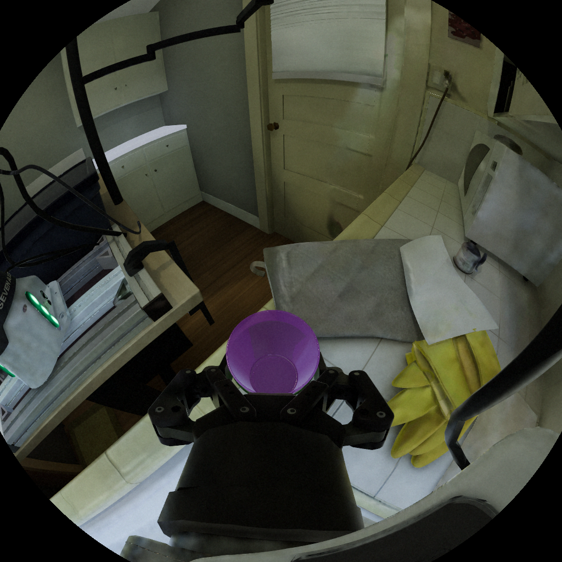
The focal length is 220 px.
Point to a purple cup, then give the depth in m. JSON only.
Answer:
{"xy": [278, 337], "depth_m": 0.224}

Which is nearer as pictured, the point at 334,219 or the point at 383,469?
the point at 383,469

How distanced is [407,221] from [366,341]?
13.60 inches

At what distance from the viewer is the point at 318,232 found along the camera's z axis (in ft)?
5.04

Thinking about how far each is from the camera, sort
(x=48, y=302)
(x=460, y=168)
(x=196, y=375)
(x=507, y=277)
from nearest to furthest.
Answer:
(x=196, y=375)
(x=48, y=302)
(x=507, y=277)
(x=460, y=168)

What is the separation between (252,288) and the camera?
4.889ft

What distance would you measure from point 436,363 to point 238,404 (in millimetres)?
223

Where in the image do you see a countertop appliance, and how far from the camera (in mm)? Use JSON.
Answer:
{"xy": [501, 196], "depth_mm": 278}

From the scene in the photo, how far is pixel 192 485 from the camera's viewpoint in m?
0.04

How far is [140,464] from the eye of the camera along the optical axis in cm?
16.2

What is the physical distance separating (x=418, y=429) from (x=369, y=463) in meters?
0.07

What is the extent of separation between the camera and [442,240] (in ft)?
1.31

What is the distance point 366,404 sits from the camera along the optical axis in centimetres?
10.8

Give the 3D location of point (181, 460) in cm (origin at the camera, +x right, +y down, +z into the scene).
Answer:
(-12.6, 22.8, 19.2)

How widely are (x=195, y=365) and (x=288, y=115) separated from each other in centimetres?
157.3

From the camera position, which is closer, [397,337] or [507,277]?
[397,337]

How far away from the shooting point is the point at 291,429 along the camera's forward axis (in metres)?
0.07

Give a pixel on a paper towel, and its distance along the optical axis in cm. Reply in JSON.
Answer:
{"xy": [447, 312], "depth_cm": 23.7}

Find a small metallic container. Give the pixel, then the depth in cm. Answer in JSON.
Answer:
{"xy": [472, 259], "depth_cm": 31.7}

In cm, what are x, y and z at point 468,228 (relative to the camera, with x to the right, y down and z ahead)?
(45.7, -12.9, 38.5)

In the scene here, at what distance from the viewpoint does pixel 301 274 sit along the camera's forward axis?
0.985 feet
